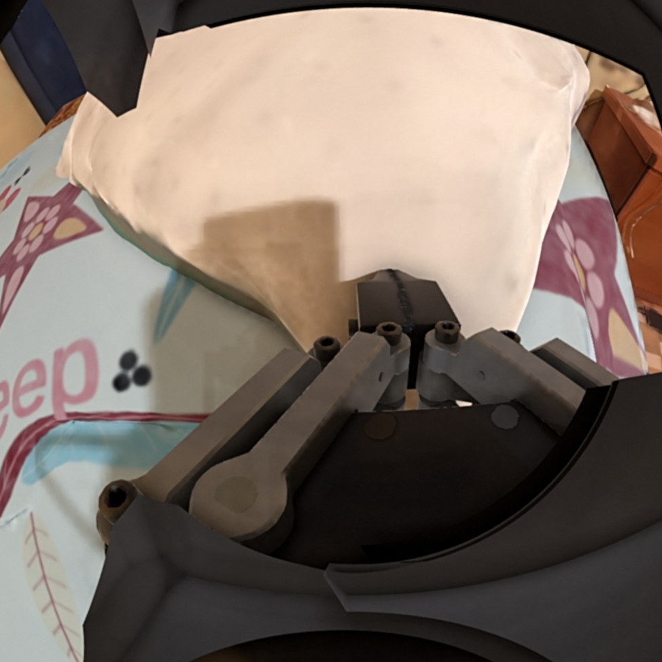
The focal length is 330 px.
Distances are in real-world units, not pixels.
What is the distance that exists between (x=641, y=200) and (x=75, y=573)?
3.271 ft

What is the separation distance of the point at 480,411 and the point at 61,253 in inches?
12.85

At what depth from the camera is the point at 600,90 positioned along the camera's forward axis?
47.3 centimetres

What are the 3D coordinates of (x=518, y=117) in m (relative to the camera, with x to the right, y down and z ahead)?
(0.083, -0.094, 0.106)

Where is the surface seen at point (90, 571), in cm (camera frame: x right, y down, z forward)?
(-14.1, 14.3, 11.8)

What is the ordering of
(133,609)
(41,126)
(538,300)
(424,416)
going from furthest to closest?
(41,126) > (538,300) > (424,416) > (133,609)

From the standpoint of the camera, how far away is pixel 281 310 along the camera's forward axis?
14.1cm

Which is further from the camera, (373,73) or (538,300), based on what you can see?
(538,300)

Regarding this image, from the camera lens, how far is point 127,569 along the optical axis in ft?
0.037

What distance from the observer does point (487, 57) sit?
112 mm

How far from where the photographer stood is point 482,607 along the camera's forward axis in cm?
1.1

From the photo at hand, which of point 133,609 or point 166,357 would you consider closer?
point 133,609

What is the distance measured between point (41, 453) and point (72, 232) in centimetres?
19.6

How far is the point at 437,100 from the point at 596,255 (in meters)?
0.157

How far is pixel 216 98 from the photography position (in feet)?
0.482

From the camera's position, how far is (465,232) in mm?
106

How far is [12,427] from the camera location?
0.516ft

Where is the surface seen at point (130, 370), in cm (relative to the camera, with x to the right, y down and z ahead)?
(-11.8, 2.3, 16.7)

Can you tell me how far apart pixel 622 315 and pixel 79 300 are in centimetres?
39.3

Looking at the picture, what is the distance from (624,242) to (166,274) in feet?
3.068

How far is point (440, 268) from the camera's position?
4.42 inches

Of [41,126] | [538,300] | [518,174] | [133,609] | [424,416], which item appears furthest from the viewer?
[41,126]

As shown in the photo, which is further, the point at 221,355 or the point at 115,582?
the point at 221,355
